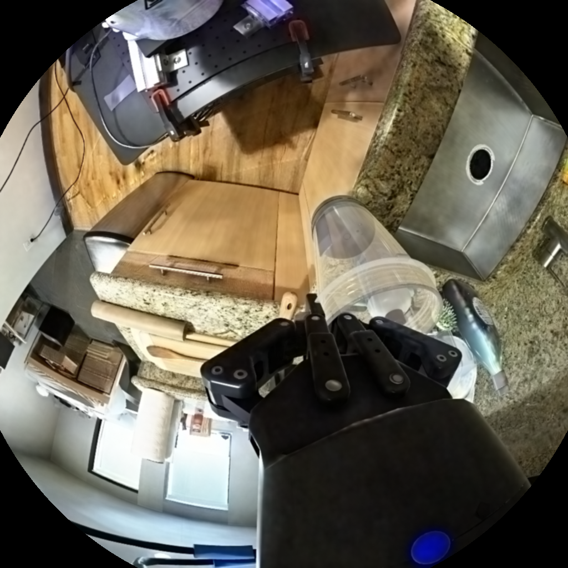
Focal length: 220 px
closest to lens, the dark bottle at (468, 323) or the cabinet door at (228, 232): The dark bottle
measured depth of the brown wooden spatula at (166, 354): 59.0 cm
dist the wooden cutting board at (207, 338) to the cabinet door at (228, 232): 34.9 cm
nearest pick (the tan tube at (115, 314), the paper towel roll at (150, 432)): The tan tube
